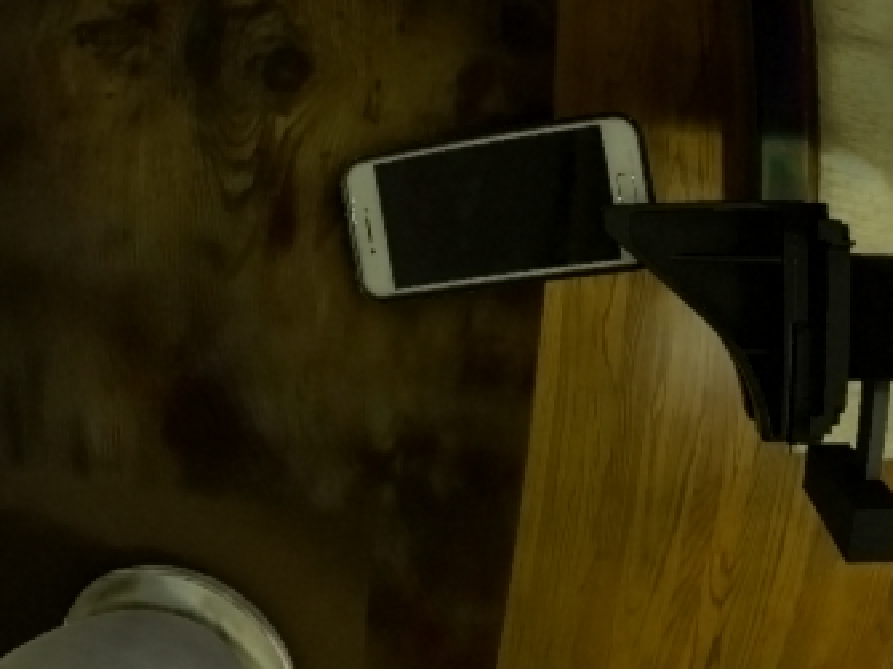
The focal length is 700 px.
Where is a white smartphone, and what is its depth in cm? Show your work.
Location: (451, 187)
Opposite edges: (489, 131), (510, 285)
Size in the image = √((510 - 489)² + (285 - 131)²) = 155 px
True size ≈ 7.0 cm
Depth = focal length · true size / size in the image = 700 · 7.0 / 155 = 31.6 cm
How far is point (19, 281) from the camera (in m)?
0.369
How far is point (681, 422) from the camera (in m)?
1.060
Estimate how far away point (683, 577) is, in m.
1.114
